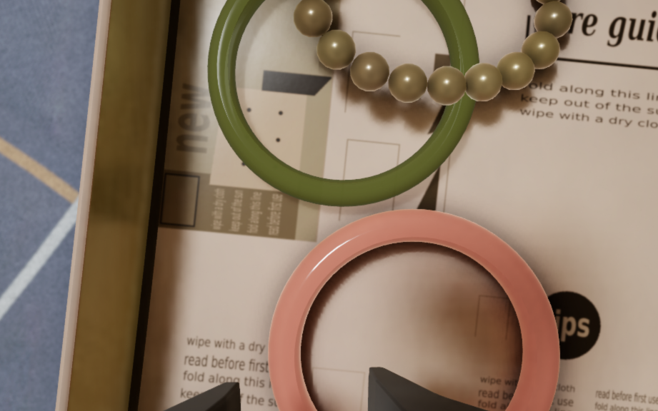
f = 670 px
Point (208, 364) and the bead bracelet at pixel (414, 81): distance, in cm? Roughly 9.3 centimetres.
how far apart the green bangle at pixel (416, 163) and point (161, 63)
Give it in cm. About 7.4 centimetres.
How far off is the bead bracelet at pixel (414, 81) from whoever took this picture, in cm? 16.0 centimetres, roughly.
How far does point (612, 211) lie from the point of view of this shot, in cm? Looks like 18.3 centimetres.
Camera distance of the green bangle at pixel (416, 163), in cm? It's roughly 17.1 centimetres from the lens.
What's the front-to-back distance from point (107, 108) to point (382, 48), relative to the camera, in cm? Roughly 4.0 centimetres.
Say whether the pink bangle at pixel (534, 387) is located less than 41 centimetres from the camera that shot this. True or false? True
